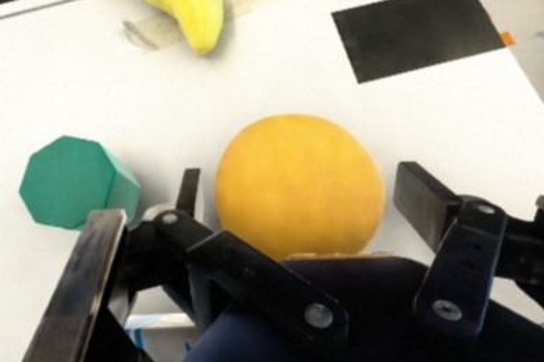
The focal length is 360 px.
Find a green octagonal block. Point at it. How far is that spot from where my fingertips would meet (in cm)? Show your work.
Where the fingertips would meet: at (293, 168), depth: about 17.1 cm
Green octagonal block: at (91, 185), depth: about 14.2 cm
Ahead = object depth - fingertip depth = 14.2 - 17.1 = -2.9 cm
Right of the fingertips: about -8.6 cm
Down from the fingertips: about 0.5 cm
Straight-line distance = sqrt(ahead^2 + right^2 + down^2) = sqrt((-2.9)^2 + (-8.6)^2 + 0.5^2) = 9.1 cm
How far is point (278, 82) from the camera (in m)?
0.197
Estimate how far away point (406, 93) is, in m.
0.193
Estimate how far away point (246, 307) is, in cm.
8.1
